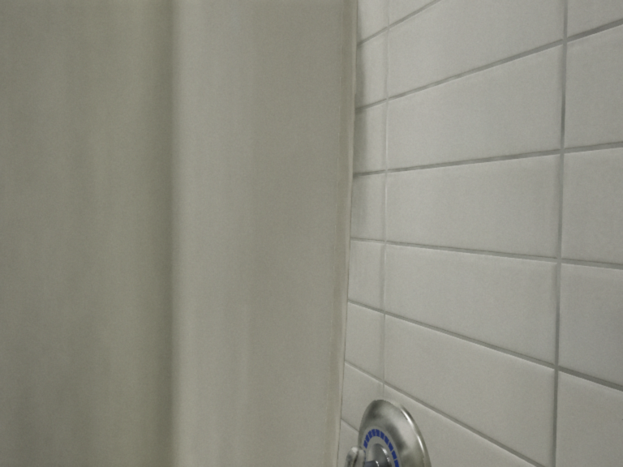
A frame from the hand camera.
1. which is deeper the spot at [191, 305] or the spot at [132, 148]
Tell me briefly.
It would be the spot at [191, 305].
2. How much more distant than the spot at [88, 14] is the spot at [172, 147]? In cm, please. Tell me briefly.
7.7 cm more distance.
3. Let me know the depth of the spot at [203, 446]. In cm, please. Tell me briefly.
About 26.5 cm.
4. How far is the spot at [123, 26] from where the picture was taken? In cm, please. Tell me briefly.
20.8 cm or so.
5. What distance is the spot at [74, 175] from the camera at? In cm, please. Tell me briefly.
Roughly 16.9 cm from the viewpoint.
6. Give me the direct distance from the spot at [74, 175] to the spot at [88, 14]. In cm, please. Tell me briefly.
Best guess: 5.3 cm.
